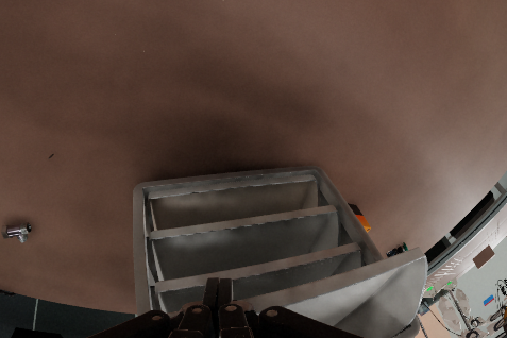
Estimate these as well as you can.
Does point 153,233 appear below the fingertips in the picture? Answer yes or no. No.
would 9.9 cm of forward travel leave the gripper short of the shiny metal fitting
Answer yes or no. Yes.
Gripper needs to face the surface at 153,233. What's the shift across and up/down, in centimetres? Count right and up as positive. -8.5, 0.1
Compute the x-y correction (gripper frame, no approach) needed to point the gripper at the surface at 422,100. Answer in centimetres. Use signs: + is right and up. 33.6, 20.2
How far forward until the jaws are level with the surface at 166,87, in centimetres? 13.5
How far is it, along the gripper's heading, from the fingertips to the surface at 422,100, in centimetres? 21.6
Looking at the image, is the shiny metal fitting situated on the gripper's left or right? left
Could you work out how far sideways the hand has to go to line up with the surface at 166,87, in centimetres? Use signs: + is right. -6.8
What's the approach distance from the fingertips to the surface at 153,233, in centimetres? 13.6
